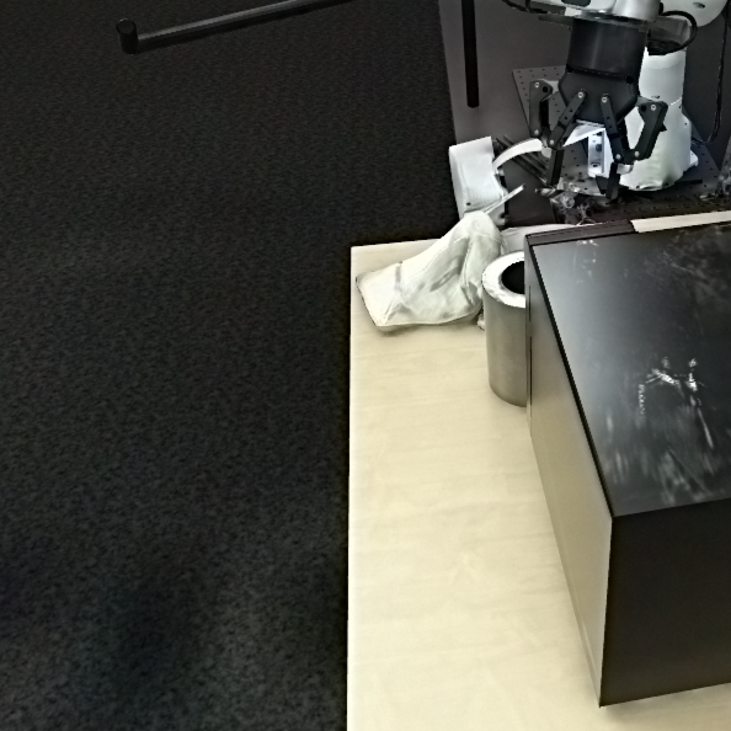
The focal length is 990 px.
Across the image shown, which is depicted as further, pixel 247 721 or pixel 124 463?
pixel 124 463

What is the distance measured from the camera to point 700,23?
4.357 ft

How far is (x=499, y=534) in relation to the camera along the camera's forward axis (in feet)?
3.282

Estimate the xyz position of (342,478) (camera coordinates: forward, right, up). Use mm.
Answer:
(2241, -42, -249)

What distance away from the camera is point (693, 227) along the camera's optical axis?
0.866 m

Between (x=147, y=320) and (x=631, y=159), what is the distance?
1.972 meters

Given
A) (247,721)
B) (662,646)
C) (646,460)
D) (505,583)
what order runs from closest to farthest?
(646,460)
(662,646)
(505,583)
(247,721)

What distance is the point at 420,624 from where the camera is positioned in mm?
939

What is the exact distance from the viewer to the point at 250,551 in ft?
6.974

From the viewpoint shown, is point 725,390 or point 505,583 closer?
point 725,390

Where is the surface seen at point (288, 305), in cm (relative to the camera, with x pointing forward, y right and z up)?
(271.9, -19.6, 16.2)

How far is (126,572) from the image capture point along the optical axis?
2.132m

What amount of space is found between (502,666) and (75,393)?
1869 mm

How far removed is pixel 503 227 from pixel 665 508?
0.995 meters

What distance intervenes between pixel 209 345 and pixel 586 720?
1.919 meters

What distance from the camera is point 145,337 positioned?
2.689 m

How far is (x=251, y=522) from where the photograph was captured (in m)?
2.183
